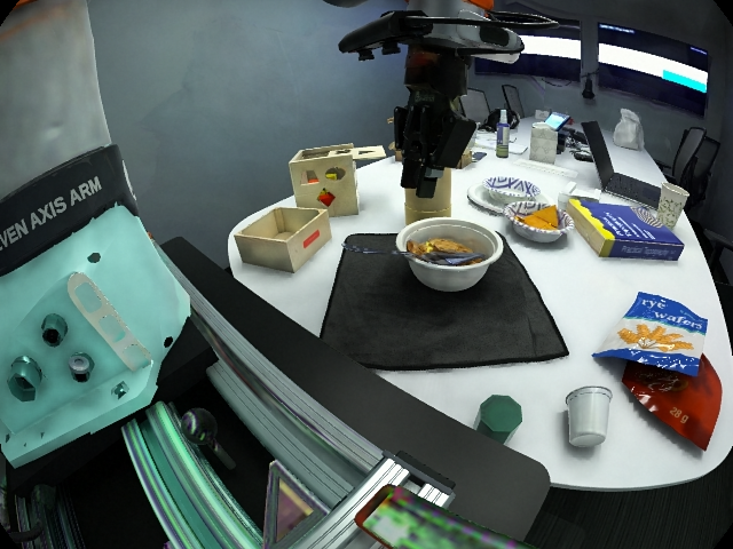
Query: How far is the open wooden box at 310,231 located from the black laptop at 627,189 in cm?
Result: 102
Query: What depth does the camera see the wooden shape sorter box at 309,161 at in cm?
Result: 61
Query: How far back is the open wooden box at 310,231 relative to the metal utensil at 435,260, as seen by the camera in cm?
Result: 12
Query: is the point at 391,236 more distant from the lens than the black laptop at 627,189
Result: no
